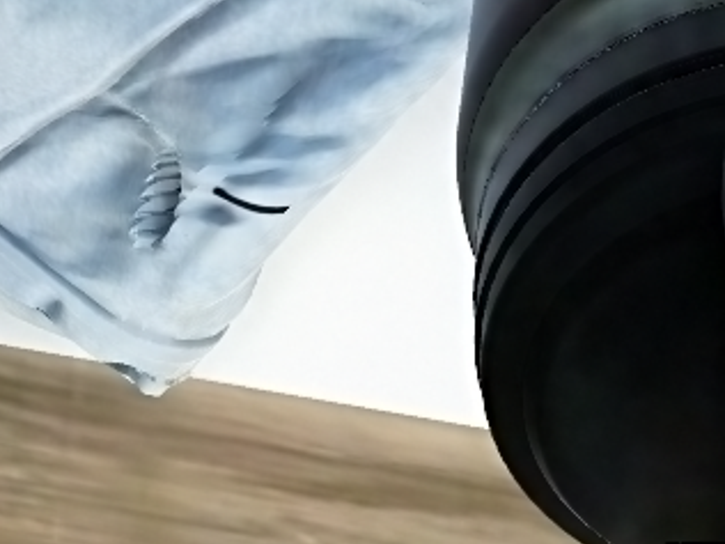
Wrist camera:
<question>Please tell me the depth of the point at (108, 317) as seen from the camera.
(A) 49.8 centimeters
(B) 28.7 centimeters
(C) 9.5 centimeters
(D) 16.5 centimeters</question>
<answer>A</answer>
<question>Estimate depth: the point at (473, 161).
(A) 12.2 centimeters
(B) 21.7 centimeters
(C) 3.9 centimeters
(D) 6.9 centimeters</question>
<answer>B</answer>
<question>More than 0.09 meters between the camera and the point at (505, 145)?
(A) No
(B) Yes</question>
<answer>B</answer>
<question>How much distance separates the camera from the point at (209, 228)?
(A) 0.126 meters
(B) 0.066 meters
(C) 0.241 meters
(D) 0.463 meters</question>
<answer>D</answer>
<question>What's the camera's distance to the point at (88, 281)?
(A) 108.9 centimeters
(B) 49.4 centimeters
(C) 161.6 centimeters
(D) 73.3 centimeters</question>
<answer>B</answer>
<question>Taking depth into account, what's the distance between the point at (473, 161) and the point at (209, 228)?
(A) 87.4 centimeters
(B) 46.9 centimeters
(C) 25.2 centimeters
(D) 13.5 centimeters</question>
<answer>C</answer>
